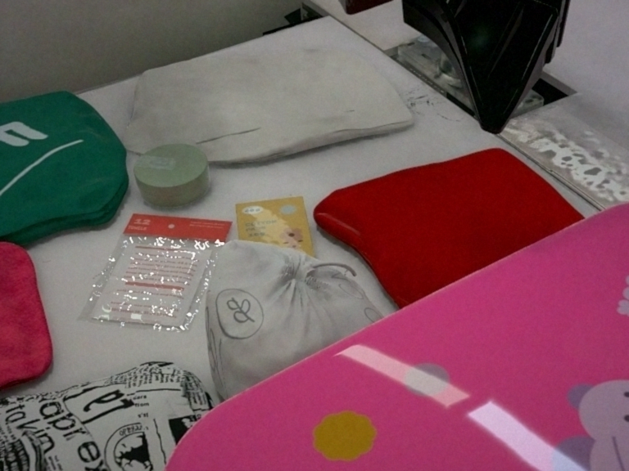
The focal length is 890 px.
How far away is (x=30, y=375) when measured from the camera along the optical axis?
721 millimetres

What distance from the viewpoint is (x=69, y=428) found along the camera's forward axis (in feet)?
2.13

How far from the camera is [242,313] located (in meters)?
0.63

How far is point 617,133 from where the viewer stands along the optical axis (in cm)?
95.0

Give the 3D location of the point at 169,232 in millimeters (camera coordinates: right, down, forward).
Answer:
(-142, -3, 862)

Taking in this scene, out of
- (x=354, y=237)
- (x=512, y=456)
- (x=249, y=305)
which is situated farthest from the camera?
(x=354, y=237)

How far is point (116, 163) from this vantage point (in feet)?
3.05

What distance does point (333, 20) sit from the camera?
118.5cm

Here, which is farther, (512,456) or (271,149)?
(271,149)

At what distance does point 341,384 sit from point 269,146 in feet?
1.72

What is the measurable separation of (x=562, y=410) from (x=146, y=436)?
0.33m

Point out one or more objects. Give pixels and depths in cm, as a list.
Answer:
- green round container (192, 196): 89.4 cm

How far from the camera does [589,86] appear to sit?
102.5 centimetres

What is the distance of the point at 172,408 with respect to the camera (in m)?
0.66

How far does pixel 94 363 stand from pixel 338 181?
0.32 meters

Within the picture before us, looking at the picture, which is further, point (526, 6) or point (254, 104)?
point (254, 104)

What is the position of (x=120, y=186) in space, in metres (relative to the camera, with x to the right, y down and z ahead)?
(-0.197, -0.050, 0.900)

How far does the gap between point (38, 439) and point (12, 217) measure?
282mm
